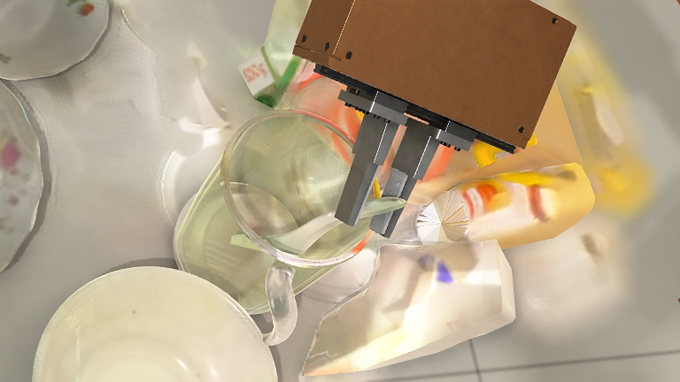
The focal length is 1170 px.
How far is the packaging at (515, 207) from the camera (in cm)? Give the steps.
Actual size ≈ 14.1 cm
Opposite edges: (417, 228), (593, 192)
Size in the image = sqrt((593 - 417)^2 + (228 - 192)^2) = 180 px
Distance from the camera = focal length * actual size / size in the image = 1170 * 14.1 / 180 = 91.7 cm
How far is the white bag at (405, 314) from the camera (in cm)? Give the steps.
Actual size ≈ 8.4 cm
Opposite edges: (395, 244), (412, 358)
Size in the image = sqrt((412 - 395)^2 + (358 - 244)^2) = 115 px
Distance from the camera = focal length * actual size / size in the image = 1170 * 8.4 / 115 = 85.5 cm
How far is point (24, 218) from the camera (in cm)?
76.2
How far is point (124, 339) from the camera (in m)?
0.779
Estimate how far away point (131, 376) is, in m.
0.776
